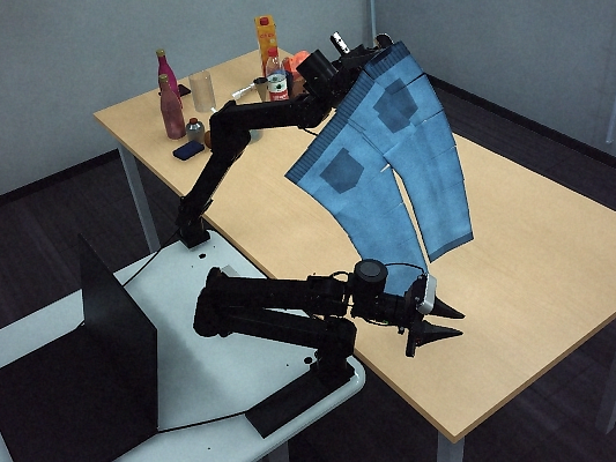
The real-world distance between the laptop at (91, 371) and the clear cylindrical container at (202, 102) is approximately 1.17 meters.
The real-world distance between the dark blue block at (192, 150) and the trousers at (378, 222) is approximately 0.97 meters.
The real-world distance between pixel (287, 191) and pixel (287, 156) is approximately 0.19 meters.
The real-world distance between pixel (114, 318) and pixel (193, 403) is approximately 0.24 meters.
